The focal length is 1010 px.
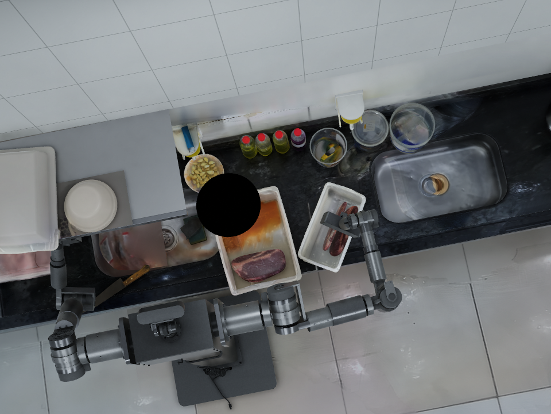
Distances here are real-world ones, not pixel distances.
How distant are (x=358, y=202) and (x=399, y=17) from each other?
3.776 feet

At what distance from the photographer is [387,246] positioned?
4.105 metres

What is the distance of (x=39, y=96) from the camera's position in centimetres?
325.2

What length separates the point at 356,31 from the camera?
3196mm

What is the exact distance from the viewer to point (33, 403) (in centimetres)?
496.3

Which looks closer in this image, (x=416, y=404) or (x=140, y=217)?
(x=140, y=217)

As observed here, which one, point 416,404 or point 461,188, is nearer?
point 461,188

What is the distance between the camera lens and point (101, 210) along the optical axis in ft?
11.386

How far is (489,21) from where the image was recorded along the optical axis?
3.349 metres

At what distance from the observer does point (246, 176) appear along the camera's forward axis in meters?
4.202

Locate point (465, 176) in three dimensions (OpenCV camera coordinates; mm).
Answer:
(808, -131, 4309)

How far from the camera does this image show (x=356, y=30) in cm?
318.7

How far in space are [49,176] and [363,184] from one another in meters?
1.304

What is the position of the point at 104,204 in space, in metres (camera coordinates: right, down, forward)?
(-0.589, -0.007, 3.482)

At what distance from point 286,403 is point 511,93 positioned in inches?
72.17

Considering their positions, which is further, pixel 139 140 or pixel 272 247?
pixel 272 247

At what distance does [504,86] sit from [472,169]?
1.297 ft
